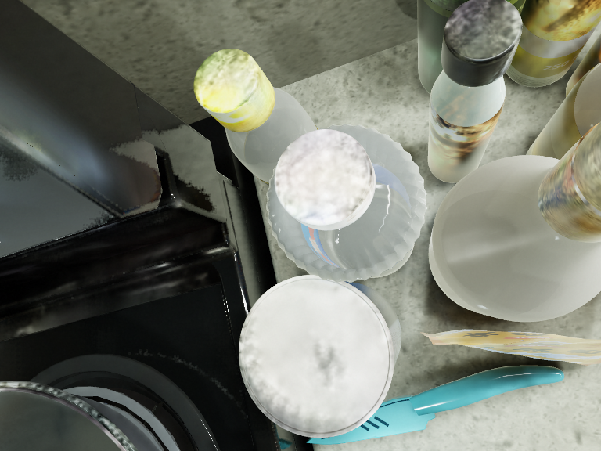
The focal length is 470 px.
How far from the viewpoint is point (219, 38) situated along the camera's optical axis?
0.340 meters

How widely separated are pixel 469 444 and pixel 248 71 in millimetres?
309

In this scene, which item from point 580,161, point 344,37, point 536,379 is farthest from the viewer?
point 344,37

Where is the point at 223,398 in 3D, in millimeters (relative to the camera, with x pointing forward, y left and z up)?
(355, 59, -132)

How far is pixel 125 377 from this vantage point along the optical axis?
0.382 meters

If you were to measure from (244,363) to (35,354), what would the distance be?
9.68 inches

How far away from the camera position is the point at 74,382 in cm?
39.4

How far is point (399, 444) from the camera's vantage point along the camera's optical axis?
366mm

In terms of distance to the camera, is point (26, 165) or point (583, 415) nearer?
point (26, 165)

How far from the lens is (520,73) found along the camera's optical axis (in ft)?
1.194

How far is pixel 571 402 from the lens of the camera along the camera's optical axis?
34.3 centimetres

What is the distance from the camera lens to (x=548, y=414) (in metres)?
0.345

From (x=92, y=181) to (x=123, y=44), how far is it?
0.160m

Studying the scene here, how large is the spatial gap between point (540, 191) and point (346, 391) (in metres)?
0.145

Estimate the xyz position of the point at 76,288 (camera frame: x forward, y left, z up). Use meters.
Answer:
(0.379, 0.186, -0.052)

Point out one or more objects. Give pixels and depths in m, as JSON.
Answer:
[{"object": "white can", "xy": [307, 384], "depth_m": 0.255}, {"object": "teal knife", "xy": [515, 374], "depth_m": 0.341}, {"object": "small bottle", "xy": [470, 35], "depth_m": 0.195}]

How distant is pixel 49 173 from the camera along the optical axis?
182 mm

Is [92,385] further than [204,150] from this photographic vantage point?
Yes
